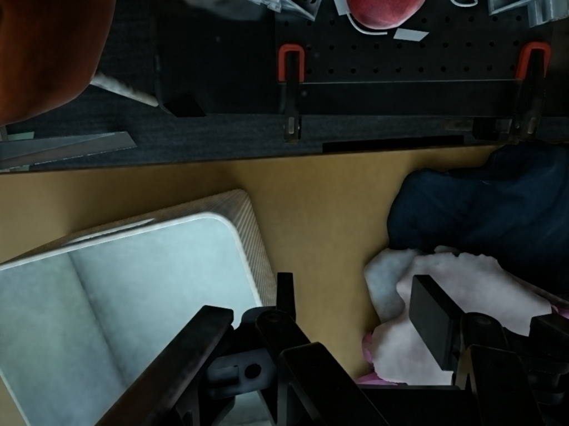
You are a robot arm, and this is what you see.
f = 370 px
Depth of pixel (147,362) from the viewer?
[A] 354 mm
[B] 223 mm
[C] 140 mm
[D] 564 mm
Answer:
[D]
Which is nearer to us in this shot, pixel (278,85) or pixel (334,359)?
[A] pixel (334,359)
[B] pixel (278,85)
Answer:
[A]
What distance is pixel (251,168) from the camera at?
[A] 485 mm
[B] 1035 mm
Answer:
[A]
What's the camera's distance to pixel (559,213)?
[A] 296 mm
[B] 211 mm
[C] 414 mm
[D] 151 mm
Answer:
[C]
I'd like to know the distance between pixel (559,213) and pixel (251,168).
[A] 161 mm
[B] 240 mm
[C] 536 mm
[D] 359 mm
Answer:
[D]
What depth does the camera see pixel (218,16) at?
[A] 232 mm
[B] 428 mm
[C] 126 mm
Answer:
[B]
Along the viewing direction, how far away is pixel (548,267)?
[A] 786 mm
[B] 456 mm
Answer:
[B]
